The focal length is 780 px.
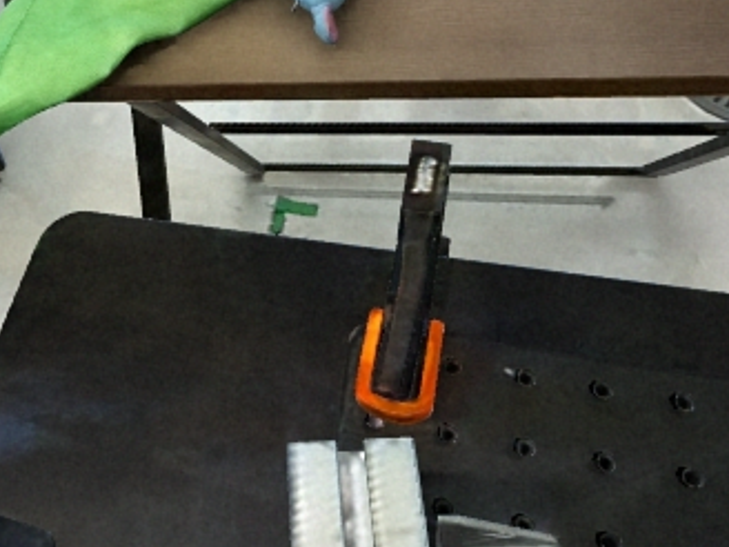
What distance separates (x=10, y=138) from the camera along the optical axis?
4.213 ft

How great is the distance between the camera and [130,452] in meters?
0.311

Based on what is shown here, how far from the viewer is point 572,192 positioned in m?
1.216

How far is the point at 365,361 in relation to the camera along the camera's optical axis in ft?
0.999

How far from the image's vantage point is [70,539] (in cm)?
29.7

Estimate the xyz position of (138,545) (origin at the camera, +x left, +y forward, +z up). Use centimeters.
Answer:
(8.7, 29.6, -9.8)

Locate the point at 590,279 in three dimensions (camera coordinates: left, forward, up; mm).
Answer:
(-85, 342, 2)

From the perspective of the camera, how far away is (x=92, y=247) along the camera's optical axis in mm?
352

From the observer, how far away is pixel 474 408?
30.8cm

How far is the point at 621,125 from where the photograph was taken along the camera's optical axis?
3.002 feet

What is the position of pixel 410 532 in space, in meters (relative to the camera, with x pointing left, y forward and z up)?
(-0.008, 0.249, -0.072)

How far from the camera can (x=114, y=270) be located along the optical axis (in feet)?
1.138
